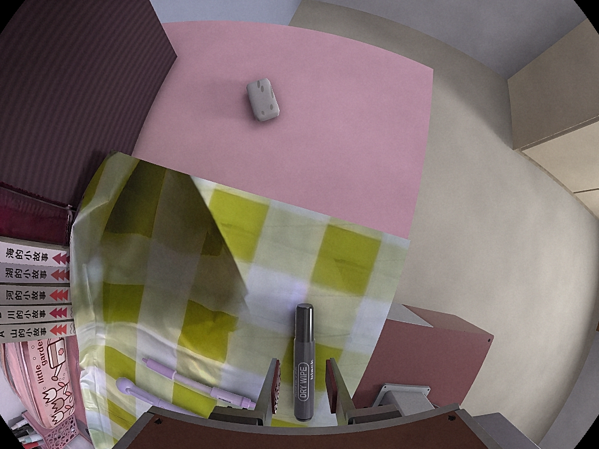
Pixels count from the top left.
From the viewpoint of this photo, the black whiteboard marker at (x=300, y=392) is 0.188 m away.
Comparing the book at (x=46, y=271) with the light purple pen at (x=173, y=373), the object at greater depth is the light purple pen.
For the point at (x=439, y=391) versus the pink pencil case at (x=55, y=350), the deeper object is the point at (x=439, y=391).
